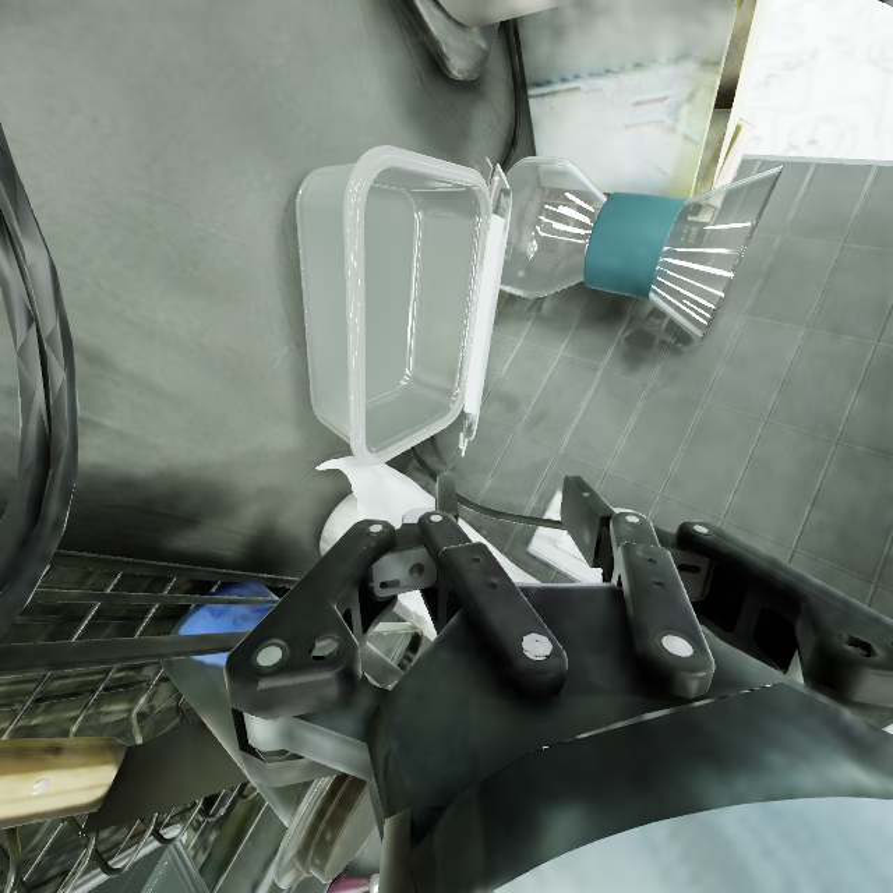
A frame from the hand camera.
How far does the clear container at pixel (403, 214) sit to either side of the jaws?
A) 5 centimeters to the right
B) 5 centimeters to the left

B) 5 centimeters to the left

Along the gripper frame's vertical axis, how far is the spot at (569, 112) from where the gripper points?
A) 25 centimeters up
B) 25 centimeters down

A) 25 centimeters up

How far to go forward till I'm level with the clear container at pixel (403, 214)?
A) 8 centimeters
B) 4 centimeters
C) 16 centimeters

C) 16 centimeters

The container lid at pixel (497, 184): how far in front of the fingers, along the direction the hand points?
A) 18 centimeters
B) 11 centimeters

A) 18 centimeters

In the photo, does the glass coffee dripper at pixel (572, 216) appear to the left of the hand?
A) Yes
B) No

B) No

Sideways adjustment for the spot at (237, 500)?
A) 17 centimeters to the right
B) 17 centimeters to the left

B) 17 centimeters to the left

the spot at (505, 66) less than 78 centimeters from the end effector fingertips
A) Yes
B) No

A) Yes

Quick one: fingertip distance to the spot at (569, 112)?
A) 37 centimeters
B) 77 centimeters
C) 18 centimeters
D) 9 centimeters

A) 37 centimeters

